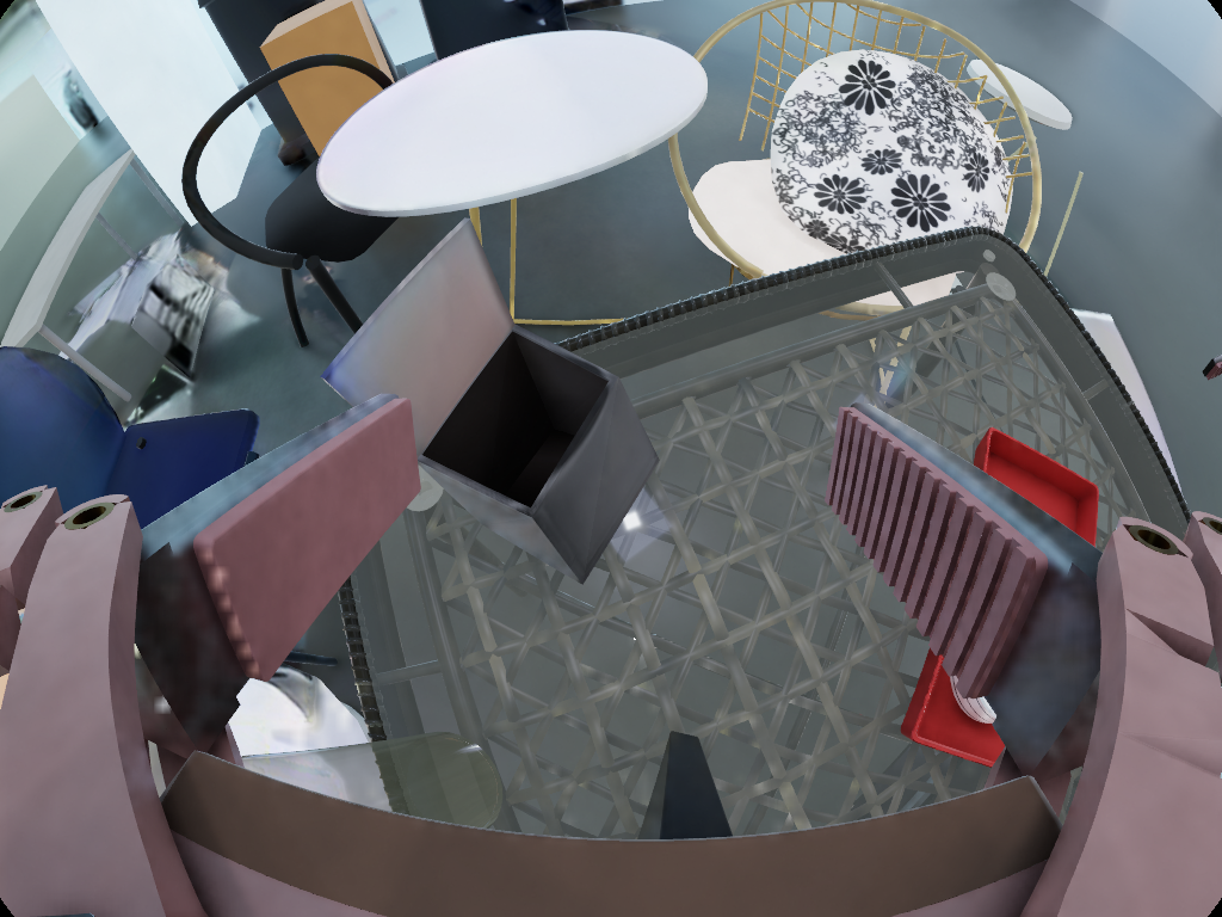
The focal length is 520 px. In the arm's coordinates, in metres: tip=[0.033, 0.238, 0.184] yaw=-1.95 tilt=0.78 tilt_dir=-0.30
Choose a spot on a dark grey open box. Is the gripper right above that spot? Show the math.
Dark grey open box: at (538, 402)
Where the gripper would land: (645, 584)
Error right in the picture ≈ -0.059 m
Error up in the picture ≈ 0.091 m
Picture right, in the arm's axes = (cos(yaw), sin(yaw)) = (cos(-1.95), sin(-1.95)) = (-0.370, -0.929)
Picture up, in the arm's axes = (-sin(yaw), cos(yaw)) = (0.929, -0.370)
Move = error right × picture right + error up × picture up = -0.059 × (-0.370, -0.929) + 0.091 × (0.929, -0.370) = (0.106, 0.021) m
Goal = tip + move = (0.033, 0.238) + (0.106, 0.021) = (0.139, 0.259) m
Length of the move = √(0.106² + 0.021²) = 0.108 m
Lined up (within 0.02 m)? 0.108 ≥ 0.02, so no
